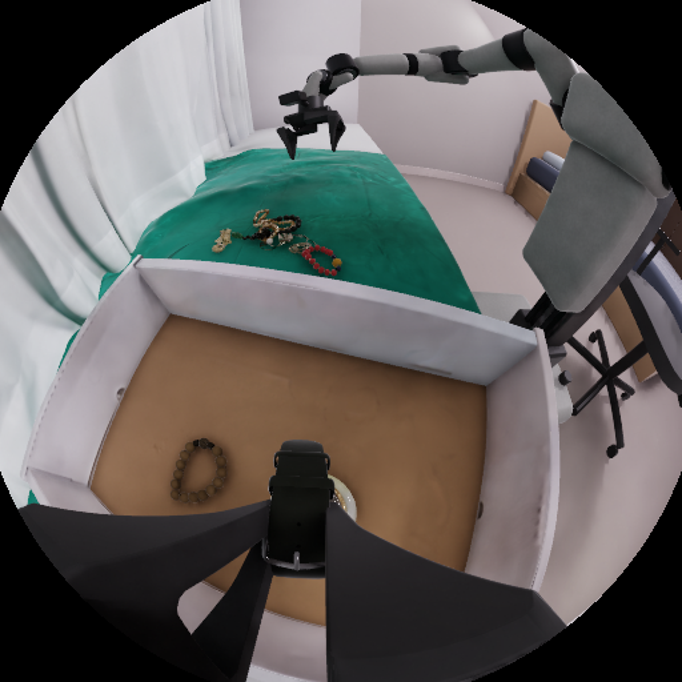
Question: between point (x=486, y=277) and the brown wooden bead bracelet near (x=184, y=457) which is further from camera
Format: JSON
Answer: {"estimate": "point (x=486, y=277)"}

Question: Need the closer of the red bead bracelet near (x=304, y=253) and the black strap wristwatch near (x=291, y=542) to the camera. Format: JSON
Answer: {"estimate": "black strap wristwatch"}

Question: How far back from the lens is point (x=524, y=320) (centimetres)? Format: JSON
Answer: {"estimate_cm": 54.7}

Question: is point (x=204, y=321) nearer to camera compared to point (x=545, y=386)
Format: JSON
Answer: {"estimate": false}

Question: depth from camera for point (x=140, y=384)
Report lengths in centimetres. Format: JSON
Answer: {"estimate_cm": 25.8}

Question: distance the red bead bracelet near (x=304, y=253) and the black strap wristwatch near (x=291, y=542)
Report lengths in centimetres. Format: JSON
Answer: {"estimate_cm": 37.5}

